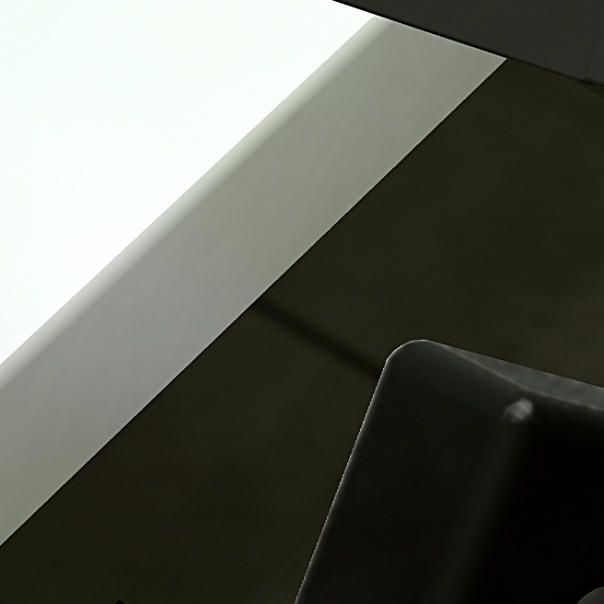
<question>Distance of the spot at (159, 547) from the lens?
Options: 3.35 meters | 6.66 meters | 1.68 meters | 13.26 meters</question>
<answer>1.68 meters</answer>
<question>The spot at (375, 598) or the spot at (573, 202), which one's closer?
Options: the spot at (573, 202) | the spot at (375, 598)</question>
<answer>the spot at (375, 598)</answer>
<question>is the spot at (337, 424) more distant from the lens than the spot at (487, 377)
Options: Yes | No</question>
<answer>Yes</answer>
<question>distance from camera to the spot at (385, 316)?
Options: 3.54 meters | 1.75 meters</question>
<answer>1.75 meters</answer>
